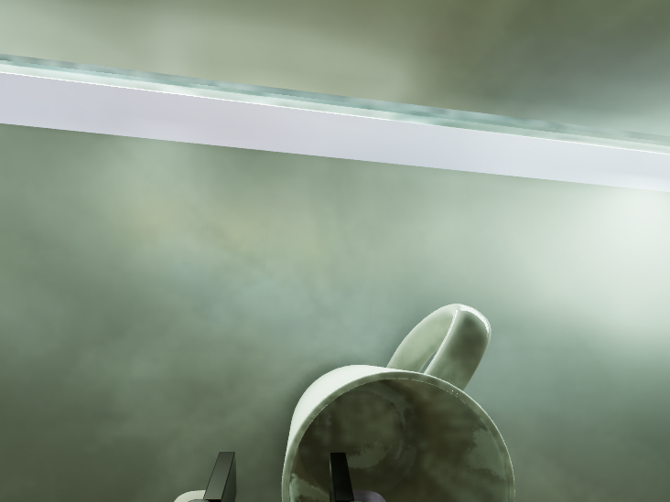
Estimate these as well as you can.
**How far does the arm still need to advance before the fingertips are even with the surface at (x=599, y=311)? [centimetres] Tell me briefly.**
8.7 centimetres forward.

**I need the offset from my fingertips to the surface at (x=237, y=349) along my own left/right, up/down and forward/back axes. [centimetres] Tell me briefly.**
Move 3.0 centimetres left, 3.7 centimetres up and 7.7 centimetres forward.

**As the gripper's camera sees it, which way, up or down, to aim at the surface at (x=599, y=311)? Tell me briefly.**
Looks like up.

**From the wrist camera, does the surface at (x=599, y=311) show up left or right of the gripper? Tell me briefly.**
It's right for the surface at (x=599, y=311).

